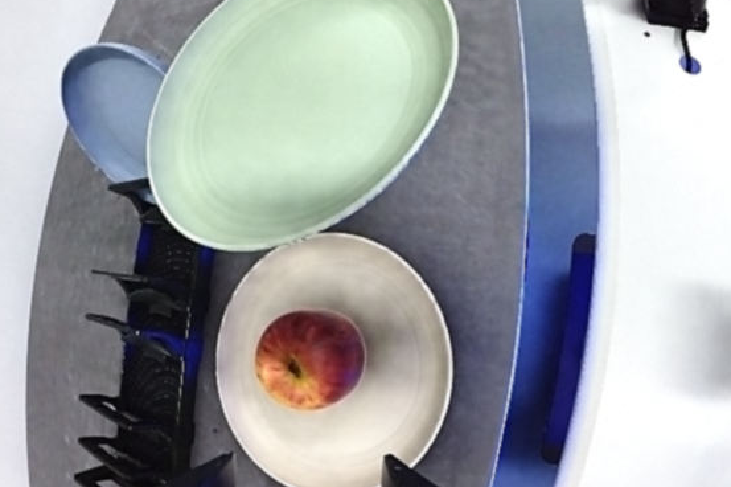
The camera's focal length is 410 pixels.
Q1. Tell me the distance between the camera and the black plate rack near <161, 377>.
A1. It's roughly 39.8 cm from the lens.

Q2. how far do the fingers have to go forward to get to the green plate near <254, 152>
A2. Around 12.0 cm to go.

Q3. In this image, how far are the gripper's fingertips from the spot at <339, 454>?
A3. Looks like 19.8 cm.

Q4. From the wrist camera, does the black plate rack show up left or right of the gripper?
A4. I'm going with left.

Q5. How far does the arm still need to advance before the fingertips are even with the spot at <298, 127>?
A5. 11.0 cm from the fingertips.

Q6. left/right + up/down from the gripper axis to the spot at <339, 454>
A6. You'd move 1.2 cm right and 9.2 cm down.

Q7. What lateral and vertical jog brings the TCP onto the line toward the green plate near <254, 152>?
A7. Approximately 3.7 cm left and 12.1 cm up.

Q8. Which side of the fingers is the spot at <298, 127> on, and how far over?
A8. Looks like 1.1 cm left.

